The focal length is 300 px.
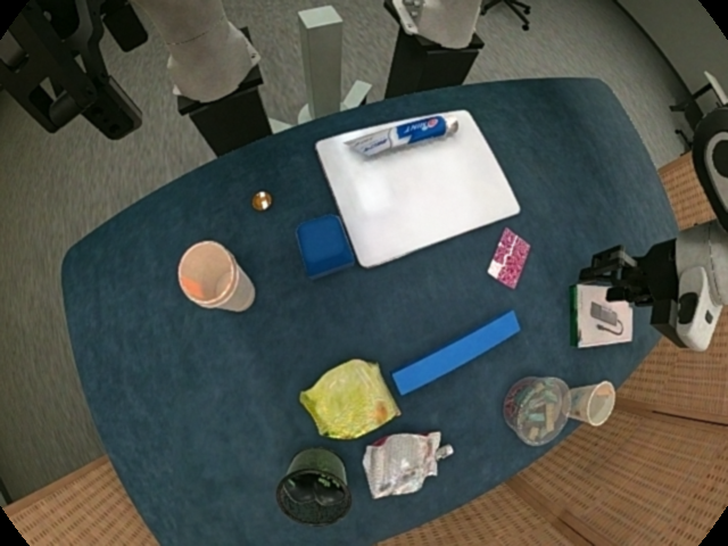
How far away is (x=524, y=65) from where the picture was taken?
56.77 inches

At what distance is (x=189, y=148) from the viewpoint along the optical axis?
3.846 feet

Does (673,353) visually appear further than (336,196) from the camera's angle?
Yes

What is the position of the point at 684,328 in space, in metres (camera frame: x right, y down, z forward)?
(0.300, 0.052, 0.158)

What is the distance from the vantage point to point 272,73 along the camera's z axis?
49.92 inches

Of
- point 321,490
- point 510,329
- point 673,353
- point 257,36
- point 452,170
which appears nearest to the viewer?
point 321,490

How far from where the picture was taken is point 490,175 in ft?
1.495

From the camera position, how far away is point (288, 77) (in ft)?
4.161

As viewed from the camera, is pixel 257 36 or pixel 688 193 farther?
pixel 257 36

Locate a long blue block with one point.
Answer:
(471, 348)

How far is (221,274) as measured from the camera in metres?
0.380

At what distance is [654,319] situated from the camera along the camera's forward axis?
19.1 cm

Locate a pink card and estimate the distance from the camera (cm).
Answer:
(505,259), 43.9 cm

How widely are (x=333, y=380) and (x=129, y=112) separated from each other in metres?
0.348

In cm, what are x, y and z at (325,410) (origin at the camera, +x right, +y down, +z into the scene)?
(-5.0, 18.0, 36.1)

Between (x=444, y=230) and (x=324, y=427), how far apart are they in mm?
330

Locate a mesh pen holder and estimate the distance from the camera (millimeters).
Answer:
(313, 462), 314 millimeters

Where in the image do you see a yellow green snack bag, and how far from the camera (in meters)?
(346, 398), 0.357 meters

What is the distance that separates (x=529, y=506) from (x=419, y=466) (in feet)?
2.013

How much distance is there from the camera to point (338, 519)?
10.75 inches

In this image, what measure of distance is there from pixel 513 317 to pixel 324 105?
714mm
